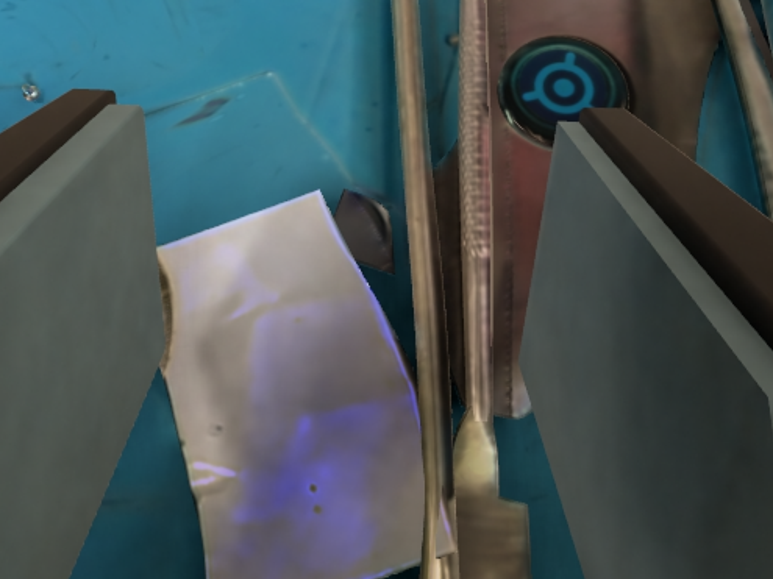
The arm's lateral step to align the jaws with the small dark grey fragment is 0.4 cm to the right.
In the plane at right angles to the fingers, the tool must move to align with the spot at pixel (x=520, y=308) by 2.3 cm to the right and 1.8 cm down.
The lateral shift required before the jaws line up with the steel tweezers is 5.6 cm to the right.
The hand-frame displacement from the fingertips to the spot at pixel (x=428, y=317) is 1.1 cm to the right, 1.6 cm down and 1.1 cm forward.
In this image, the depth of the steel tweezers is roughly 9.4 cm.
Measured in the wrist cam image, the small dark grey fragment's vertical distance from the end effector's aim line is 1.3 cm down.
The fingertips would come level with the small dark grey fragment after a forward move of 2.1 cm.
